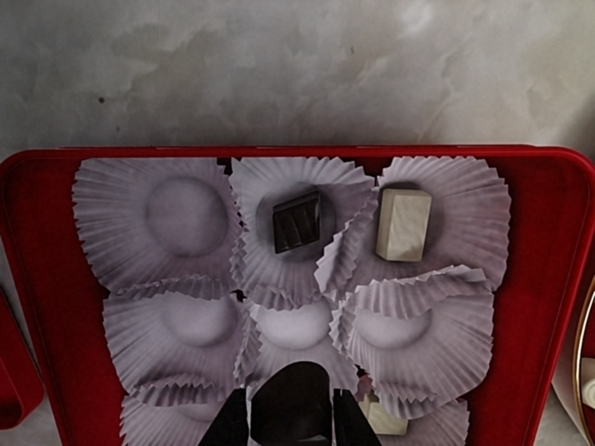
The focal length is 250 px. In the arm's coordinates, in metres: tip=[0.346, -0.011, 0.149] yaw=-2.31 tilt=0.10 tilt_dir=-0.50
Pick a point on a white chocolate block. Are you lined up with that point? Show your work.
White chocolate block: pixel (397, 207)
Spot straight below the gripper: (296, 304)
Gap right in the image ≈ 0.047 m
Gap up in the image ≈ 0.059 m
Image right, in the arm's axes = (cos(yaw), sin(yaw)) = (cos(-2.31), sin(-2.31)) = (-0.674, -0.739)
Image up, in the arm's axes = (-sin(yaw), cos(yaw)) = (0.739, -0.674)
Move = gap right × image right + gap up × image up = 0.047 × (-0.674, -0.739) + 0.059 × (0.739, -0.674) = (0.012, -0.074) m
Target = tip + move = (0.346, -0.011) + (0.012, -0.074) = (0.358, -0.085) m
Length of the move = √(0.012² + (-0.074)²) = 0.075 m
Lined up (within 0.02 m)? 0.075 ≥ 0.02, so no
